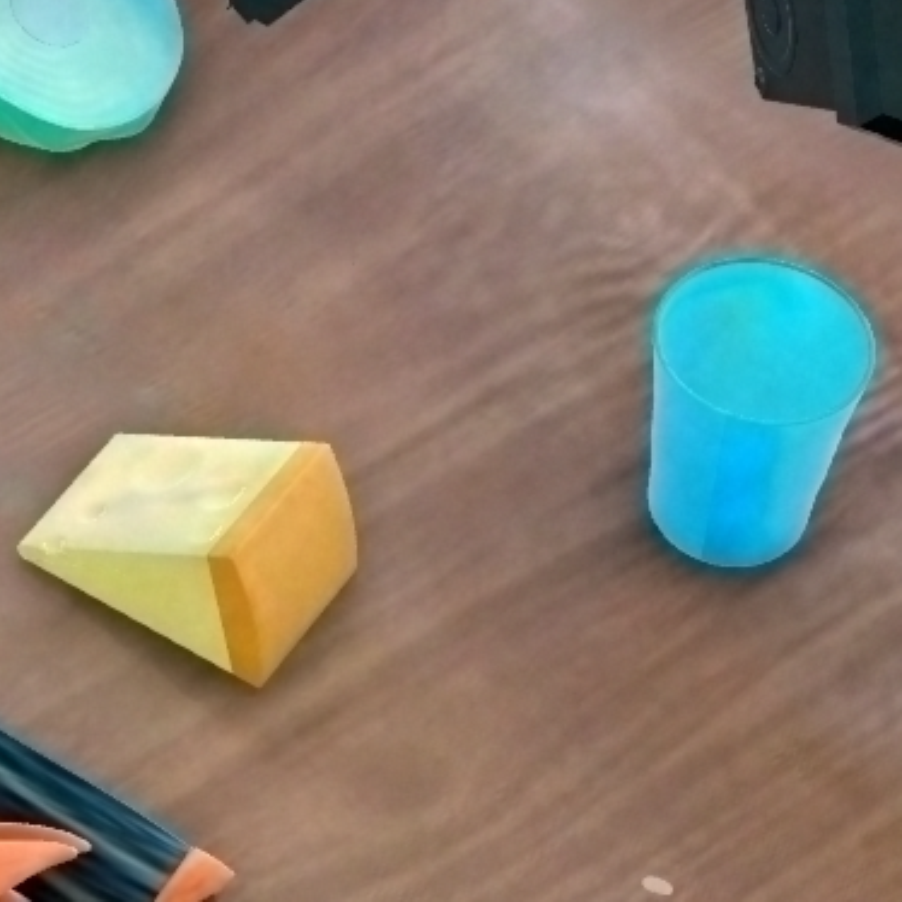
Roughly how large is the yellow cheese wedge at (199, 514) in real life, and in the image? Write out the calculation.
Real size ≈ 5.7 cm
Edges: (96, 457), (337, 591)
Size in the image = sqrt((337 - 96)^2 + (591 - 457)^2) = 276 px
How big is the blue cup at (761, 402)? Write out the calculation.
Real size ≈ 6.2 cm
Edges: (757, 564), (766, 258)
Size in the image = sqrt((766 - 757)^2 + (564 - 258)^2) = 306 px
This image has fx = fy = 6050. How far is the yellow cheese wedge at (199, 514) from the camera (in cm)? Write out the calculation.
Distance from the camera = focal length * real size / size in the image = 6050 * 5.7 / 276 = 124.9 cm
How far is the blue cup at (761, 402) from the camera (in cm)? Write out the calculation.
Distance from the camera = focal length * real size / size in the image = 6050 * 6.2 / 306 = 122.6 cm
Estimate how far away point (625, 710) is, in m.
1.188
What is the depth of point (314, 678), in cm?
119.2
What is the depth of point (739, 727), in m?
1.185
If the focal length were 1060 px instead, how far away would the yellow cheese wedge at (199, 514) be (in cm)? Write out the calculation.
Distance from the camera = focal length * real size / size in the image = 1060 * 5.7 / 276 = 21.9 cm
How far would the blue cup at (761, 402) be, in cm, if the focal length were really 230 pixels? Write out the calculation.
Distance from the camera = focal length * real size / size in the image = 230 * 6.2 / 306 = 4.7 cm
